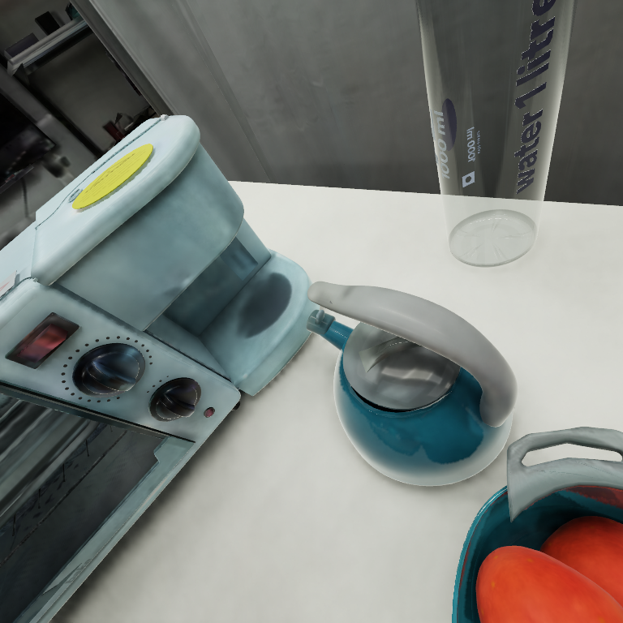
how far away is the clear water bottle at <487, 173> from the camera in this shot
Report lengths in m. Reply in plain English.
About 0.192 m.
distance from camera to the teal kettle at <453, 440>? Report lengths in m. Reply in plain English.
The teal kettle at <453, 440> sits about 0.159 m away.
Quick one: depth of pixel <603, 612>? Report lengths in m. Reply in plain English.
Around 0.089 m.
Tell me which of pixel <504, 547> and pixel <281, 221> is more distant from the lens. Reply in plain English.
Pixel <281, 221> is more distant.
How much distance separates the camera from pixel <567, 155>? Report lengths in m. Reply in plain English.
About 0.599 m.
